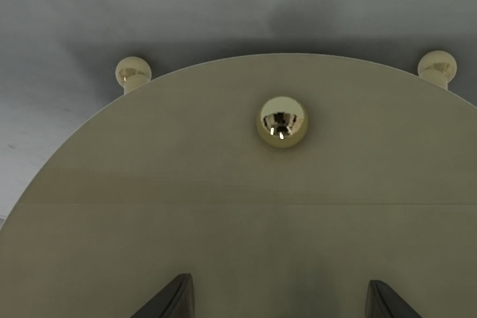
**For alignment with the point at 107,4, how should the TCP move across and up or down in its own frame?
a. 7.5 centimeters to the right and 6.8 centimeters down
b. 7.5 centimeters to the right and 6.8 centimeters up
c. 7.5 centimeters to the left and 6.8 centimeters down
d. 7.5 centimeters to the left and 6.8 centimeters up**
d.

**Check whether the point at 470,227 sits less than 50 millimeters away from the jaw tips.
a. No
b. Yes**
a.

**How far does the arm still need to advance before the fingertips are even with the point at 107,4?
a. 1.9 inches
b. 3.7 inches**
b.

